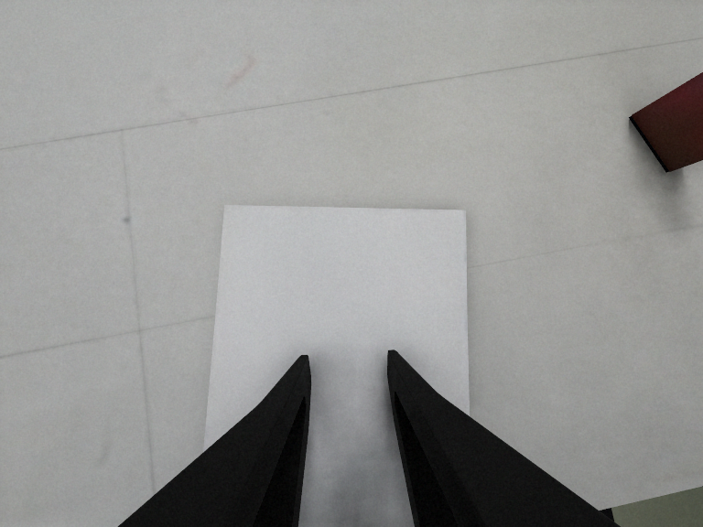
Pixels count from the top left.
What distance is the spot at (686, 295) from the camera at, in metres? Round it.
0.12 m

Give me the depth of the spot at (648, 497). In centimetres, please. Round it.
11 cm

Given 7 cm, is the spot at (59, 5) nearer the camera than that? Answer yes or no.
no

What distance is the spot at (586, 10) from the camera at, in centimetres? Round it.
13 cm

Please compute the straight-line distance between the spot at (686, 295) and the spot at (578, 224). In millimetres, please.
57 mm

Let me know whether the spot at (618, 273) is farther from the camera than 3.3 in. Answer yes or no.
yes

